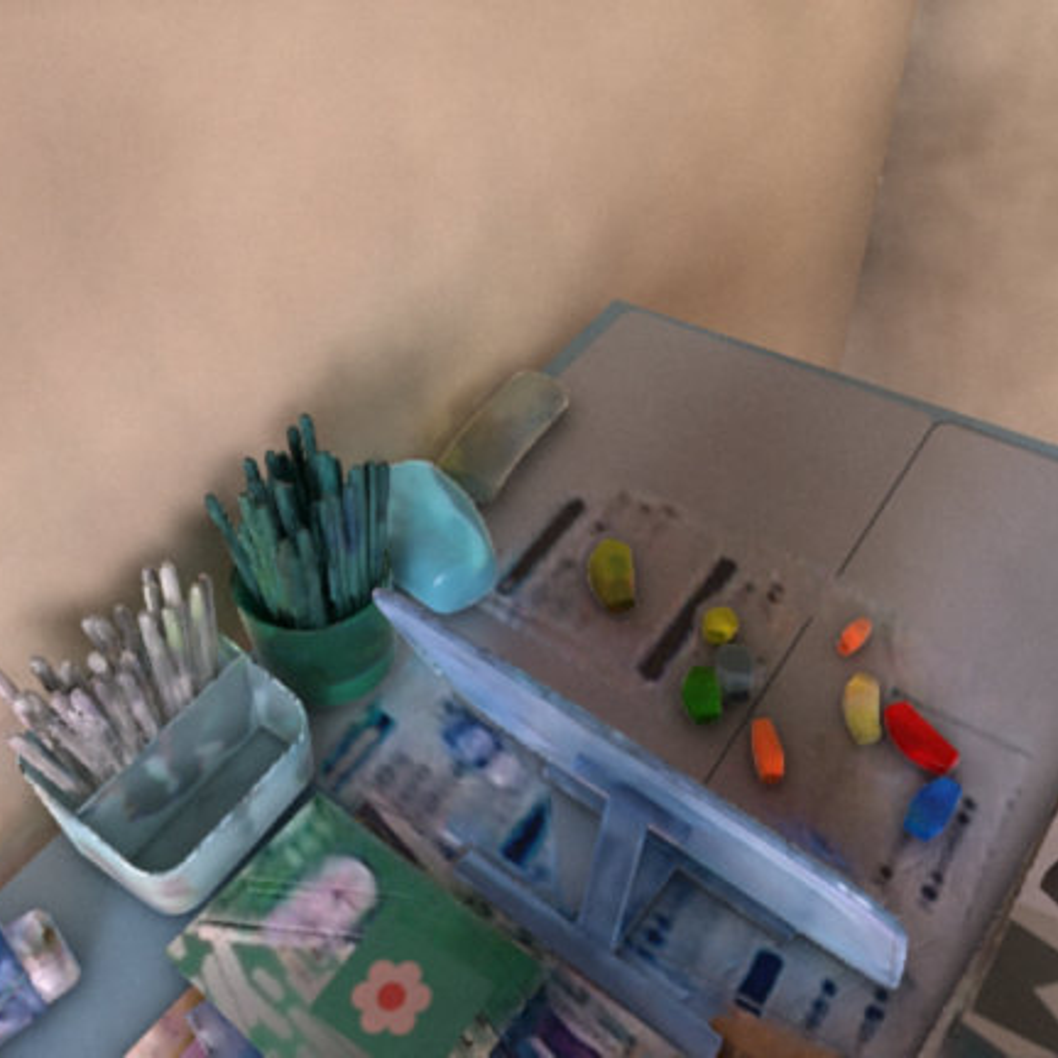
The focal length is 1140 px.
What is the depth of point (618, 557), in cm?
86.9
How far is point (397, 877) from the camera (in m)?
0.678
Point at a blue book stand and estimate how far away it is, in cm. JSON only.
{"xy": [726, 838], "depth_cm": 54.8}
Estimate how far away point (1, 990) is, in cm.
60.9
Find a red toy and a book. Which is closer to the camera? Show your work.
Red toy: at (917, 731), depth: about 75.7 cm
Book: at (963, 990), depth: about 63.8 cm
Depths: 63.8 < 75.7
Closer to the camera: book
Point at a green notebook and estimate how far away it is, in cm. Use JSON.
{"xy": [393, 934], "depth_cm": 65.4}
